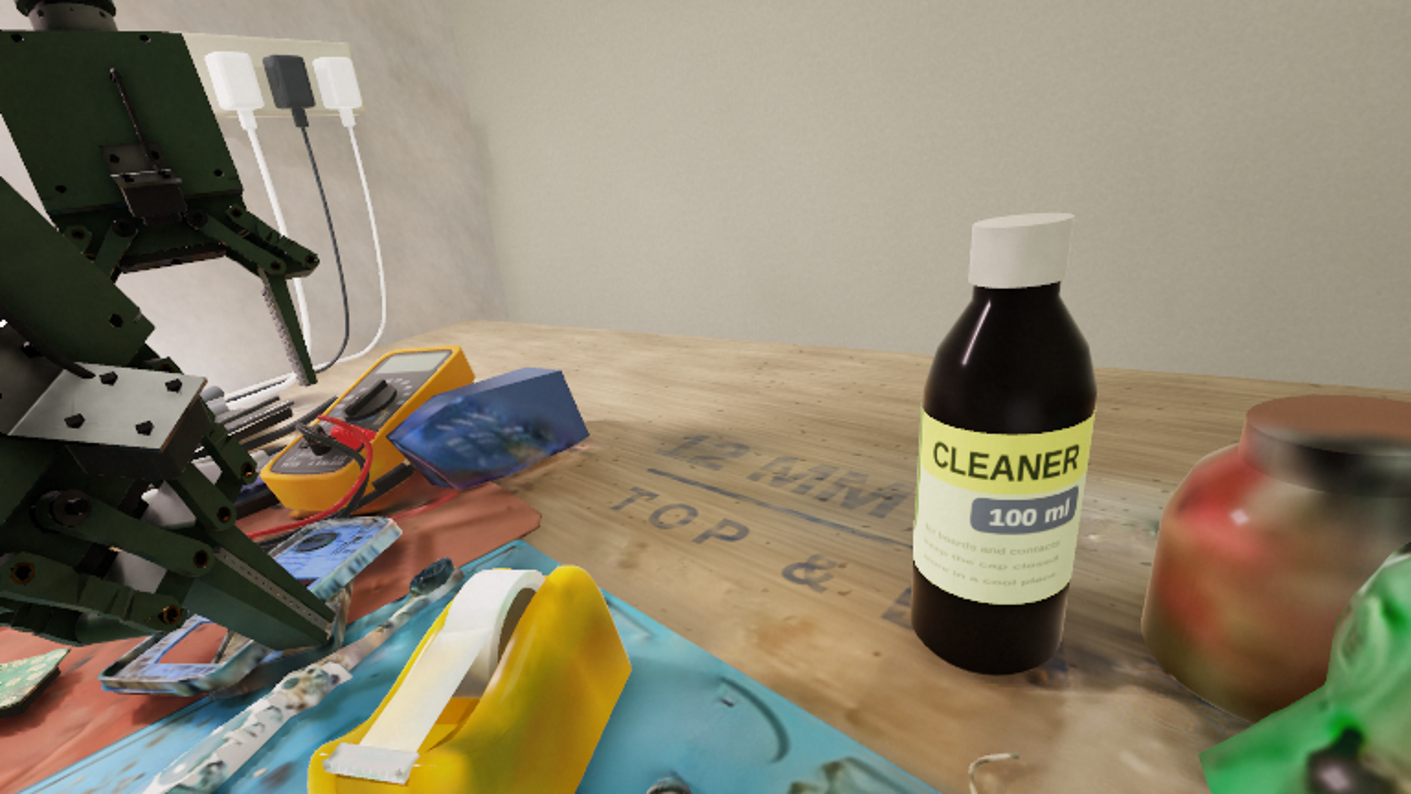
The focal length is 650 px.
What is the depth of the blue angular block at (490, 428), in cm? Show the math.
Actual span ~ 12.6 cm
Edges: (404, 457), (574, 400)
Apparent span = sqrt((574 - 404)**2 + (457 - 400)**2) = 179 px
Depth = focal length * actual span / apparent span = 650 * 12.6 / 179 = 45.8 cm
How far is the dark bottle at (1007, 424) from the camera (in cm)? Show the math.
Actual span ~ 15.3 cm
Edges: (993, 676), (1019, 215)
Apparent span = sqrt((1019 - 993)**2 + (676 - 215)**2) = 462 px
Depth = focal length * actual span / apparent span = 650 * 15.3 / 462 = 21.5 cm
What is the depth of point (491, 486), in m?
0.44
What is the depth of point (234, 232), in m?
0.40
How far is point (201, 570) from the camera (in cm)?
22.2
